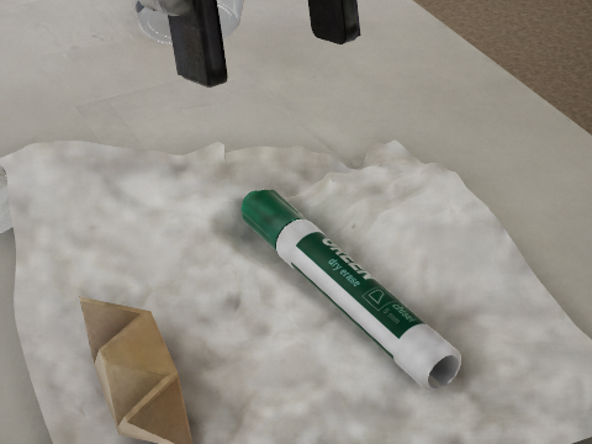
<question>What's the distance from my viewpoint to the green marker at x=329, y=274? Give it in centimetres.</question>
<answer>~50.1 cm</answer>
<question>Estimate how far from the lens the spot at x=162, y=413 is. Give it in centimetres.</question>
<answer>~43.7 cm</answer>
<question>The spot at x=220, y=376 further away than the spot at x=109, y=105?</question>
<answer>no</answer>
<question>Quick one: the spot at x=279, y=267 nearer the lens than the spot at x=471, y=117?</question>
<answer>yes</answer>
